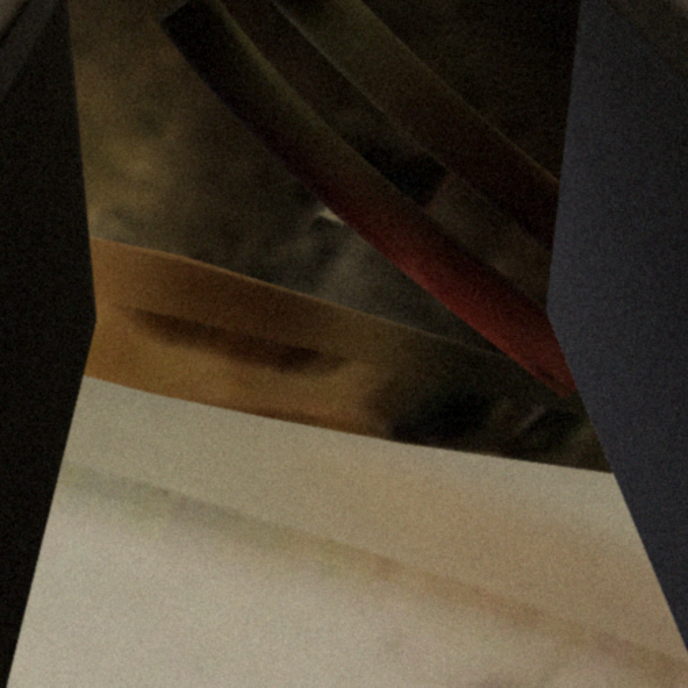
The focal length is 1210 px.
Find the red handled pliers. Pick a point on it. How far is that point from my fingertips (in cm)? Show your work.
Where the fingertips would meet: at (325, 157), depth ≈ 9.5 cm
Red handled pliers: at (375, 207), depth ≈ 24.4 cm
Forward = object depth - fingertip depth = 24.4 - 9.5 = 14.9 cm
Right of the fingertips ≈ 2.3 cm
Down from the fingertips ≈ -0.7 cm
Total distance = √(forward² + right² + down²) = √(14.9² + 2.3² + (-0.7)²) = 15.1 cm
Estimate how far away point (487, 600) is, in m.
0.217
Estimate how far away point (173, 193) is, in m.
0.258
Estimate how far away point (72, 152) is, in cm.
9.1
